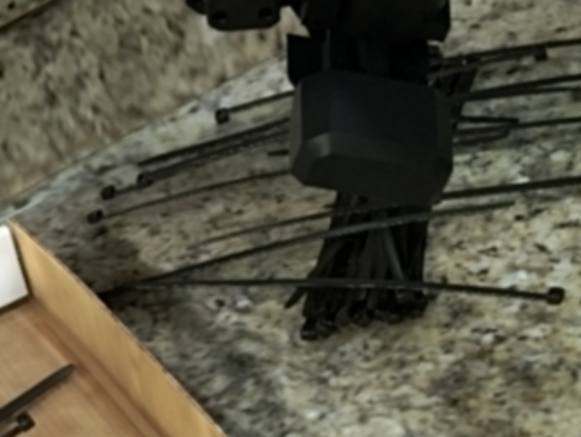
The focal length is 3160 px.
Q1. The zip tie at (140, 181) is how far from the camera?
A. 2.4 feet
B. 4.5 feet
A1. B.

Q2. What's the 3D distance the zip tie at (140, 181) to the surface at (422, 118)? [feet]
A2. 0.6 feet

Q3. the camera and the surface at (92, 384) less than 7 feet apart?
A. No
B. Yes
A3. B.

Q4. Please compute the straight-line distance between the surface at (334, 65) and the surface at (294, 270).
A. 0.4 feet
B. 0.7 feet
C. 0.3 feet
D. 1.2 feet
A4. A.

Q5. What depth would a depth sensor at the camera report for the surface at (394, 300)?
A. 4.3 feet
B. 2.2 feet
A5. A.

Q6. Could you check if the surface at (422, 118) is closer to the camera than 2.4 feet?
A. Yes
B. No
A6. B.

